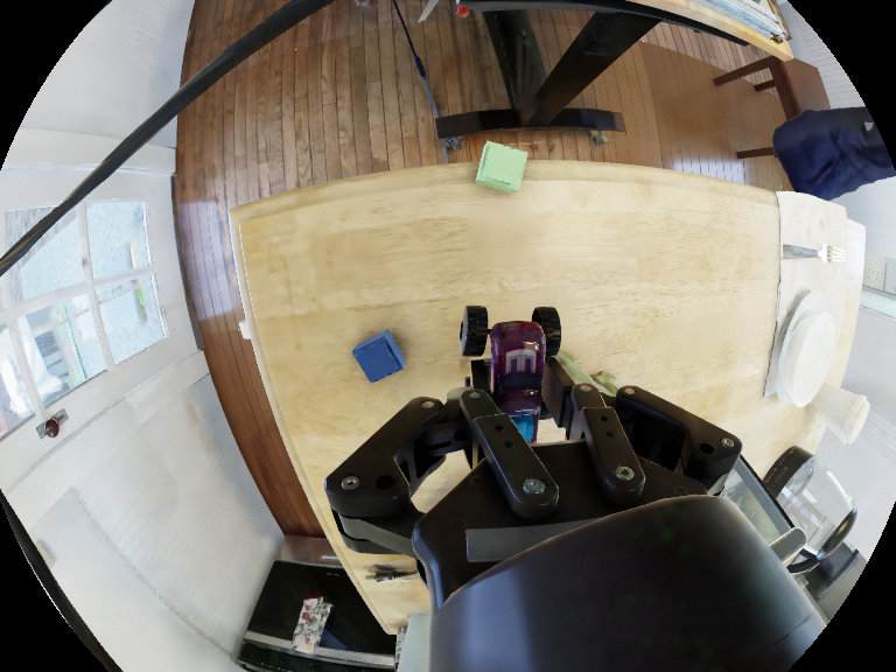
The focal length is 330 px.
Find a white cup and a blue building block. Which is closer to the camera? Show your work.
White cup: pixel (814, 403), depth ≈ 30.9 cm
Blue building block: pixel (372, 356), depth ≈ 25.6 cm
Depths: 25.6 < 30.9
Answer: blue building block
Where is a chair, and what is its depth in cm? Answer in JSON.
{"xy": [719, 83], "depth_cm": 82.5}
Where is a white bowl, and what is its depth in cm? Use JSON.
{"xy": [809, 343], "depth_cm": 27.6}
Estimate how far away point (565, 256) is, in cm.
25.7
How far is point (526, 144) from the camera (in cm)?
101.4
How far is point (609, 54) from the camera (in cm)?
40.4
